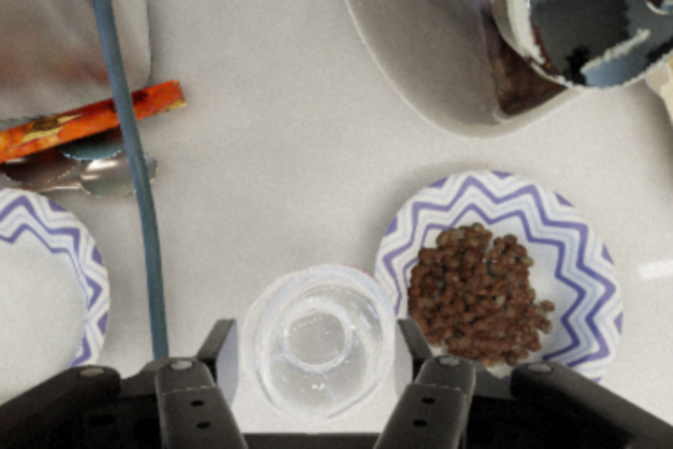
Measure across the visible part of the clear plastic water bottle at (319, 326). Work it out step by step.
Actual size ~ 6.4 cm
Opposite edges: (319, 265), (319, 423)
Size in pixels = 423 - 265 = 158 px
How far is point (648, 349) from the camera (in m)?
0.389
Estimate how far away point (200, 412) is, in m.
0.104
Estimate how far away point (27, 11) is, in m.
0.312
